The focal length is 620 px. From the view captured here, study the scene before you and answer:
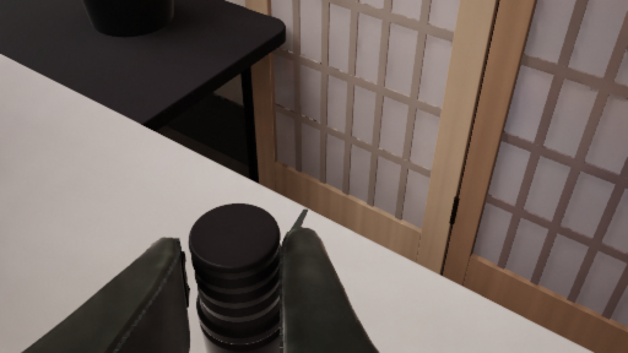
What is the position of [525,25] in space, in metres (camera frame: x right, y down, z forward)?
(0.249, -0.179, 0.733)

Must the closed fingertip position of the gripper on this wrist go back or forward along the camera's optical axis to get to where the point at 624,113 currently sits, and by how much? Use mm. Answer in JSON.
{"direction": "forward", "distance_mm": 635}

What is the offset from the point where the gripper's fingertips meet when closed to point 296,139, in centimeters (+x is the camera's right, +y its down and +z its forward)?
(-2.0, -8.0, 101.4)

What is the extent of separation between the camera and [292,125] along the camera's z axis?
3.606 ft

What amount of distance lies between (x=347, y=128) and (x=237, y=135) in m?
0.38

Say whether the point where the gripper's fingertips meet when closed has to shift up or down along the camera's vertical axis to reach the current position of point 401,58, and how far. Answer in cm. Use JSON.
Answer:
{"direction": "up", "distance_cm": 18.0}

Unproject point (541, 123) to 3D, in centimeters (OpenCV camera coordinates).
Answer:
(29.2, -6.8, 79.9)

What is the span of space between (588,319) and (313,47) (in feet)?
1.91

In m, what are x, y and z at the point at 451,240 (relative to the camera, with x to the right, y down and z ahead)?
(0.222, 0.104, 1.002)

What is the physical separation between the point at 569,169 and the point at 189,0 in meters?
0.64

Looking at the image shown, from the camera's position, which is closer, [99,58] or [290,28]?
[99,58]

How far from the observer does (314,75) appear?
3.279ft

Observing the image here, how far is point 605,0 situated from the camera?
67.5 cm

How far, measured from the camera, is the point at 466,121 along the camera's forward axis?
859 mm

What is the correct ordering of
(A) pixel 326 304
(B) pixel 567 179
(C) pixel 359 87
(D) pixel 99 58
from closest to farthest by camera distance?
(A) pixel 326 304
(B) pixel 567 179
(D) pixel 99 58
(C) pixel 359 87

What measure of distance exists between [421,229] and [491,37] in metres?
0.38

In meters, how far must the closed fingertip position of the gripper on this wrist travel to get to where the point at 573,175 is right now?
0.80

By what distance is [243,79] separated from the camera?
101.7 centimetres

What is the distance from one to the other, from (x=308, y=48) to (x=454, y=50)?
0.26 meters

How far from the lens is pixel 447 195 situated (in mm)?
955

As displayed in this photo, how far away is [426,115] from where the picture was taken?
2.979ft

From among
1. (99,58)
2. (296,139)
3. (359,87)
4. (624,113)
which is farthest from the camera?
(296,139)

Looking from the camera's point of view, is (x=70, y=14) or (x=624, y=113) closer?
(x=624, y=113)

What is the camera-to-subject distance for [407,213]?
104.4cm

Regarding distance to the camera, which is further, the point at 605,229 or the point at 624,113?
the point at 605,229

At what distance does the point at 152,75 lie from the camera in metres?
0.84

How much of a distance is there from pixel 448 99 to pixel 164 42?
0.42 m
